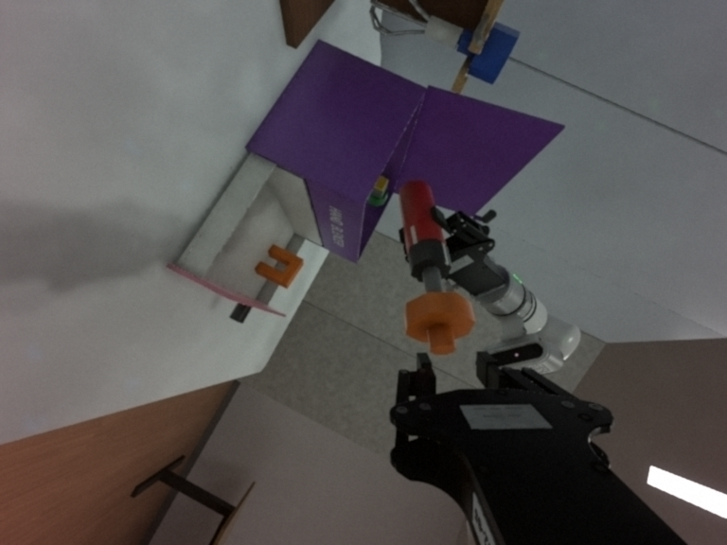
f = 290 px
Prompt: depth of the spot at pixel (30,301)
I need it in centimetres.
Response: ~15.7 cm

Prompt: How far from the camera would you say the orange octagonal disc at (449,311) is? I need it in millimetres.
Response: ~207 mm

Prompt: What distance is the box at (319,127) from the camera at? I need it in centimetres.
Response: ~27.2 cm

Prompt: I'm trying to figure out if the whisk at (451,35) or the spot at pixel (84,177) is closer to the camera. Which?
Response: The spot at pixel (84,177)

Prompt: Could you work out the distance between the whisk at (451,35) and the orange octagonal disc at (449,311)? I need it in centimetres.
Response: ~21.8 cm

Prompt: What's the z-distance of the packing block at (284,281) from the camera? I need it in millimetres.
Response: ~384 mm

